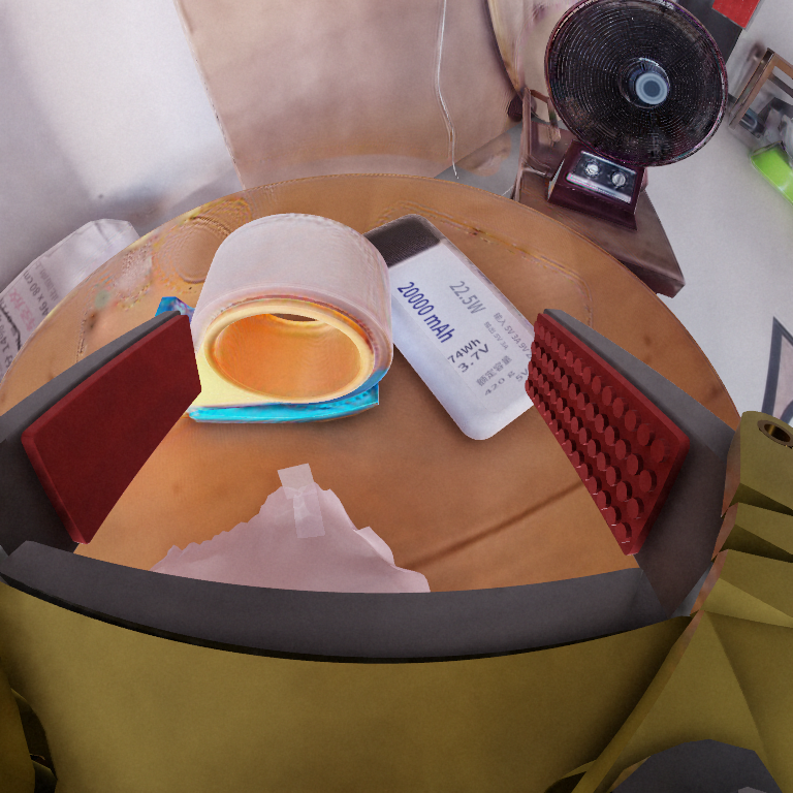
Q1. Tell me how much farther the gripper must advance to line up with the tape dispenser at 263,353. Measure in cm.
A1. 9.2

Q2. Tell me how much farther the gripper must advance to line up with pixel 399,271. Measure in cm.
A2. 13.5

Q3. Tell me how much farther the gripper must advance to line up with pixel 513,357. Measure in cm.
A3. 9.0

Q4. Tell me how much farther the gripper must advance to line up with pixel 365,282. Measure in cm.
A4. 6.1

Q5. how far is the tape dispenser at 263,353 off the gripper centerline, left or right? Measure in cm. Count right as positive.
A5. -5.9

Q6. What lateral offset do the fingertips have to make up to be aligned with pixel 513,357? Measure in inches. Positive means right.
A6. +3.0

